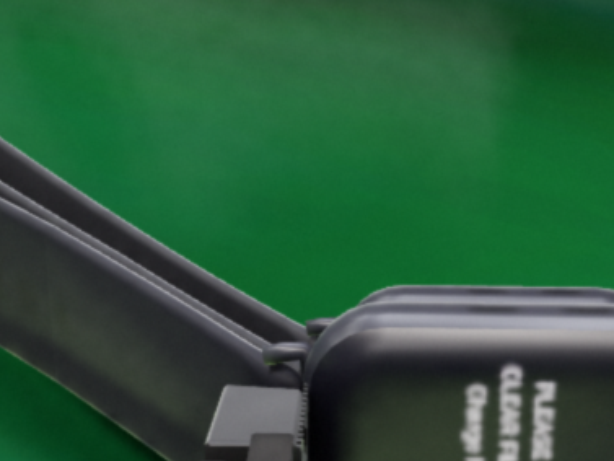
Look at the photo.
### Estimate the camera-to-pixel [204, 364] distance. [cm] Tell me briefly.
Looks like 19.8cm.

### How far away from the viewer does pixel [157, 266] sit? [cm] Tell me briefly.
Approximately 26.6cm.

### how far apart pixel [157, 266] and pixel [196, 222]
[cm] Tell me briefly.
About 6.1cm, straight-line.

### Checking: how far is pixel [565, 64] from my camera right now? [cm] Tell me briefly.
Depth: 38.4cm.

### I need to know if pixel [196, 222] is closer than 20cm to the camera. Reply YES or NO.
NO

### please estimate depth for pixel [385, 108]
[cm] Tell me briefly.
I'd say 36.6cm.

